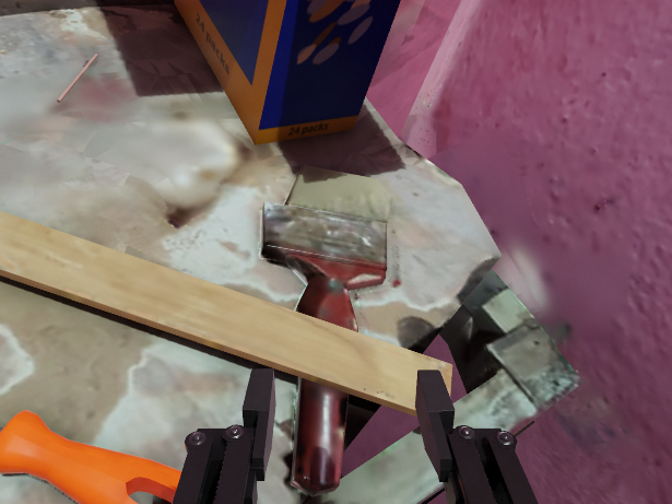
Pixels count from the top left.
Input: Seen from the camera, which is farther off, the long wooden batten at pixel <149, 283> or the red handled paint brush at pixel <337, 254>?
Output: red handled paint brush
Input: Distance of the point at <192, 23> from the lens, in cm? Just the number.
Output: 51.1
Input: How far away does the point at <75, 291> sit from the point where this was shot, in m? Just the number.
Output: 0.302
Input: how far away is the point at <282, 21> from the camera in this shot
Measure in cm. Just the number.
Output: 36.3
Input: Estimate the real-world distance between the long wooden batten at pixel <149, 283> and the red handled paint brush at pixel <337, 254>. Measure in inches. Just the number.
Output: 4.9
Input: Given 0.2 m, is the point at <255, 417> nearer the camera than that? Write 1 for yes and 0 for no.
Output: 1
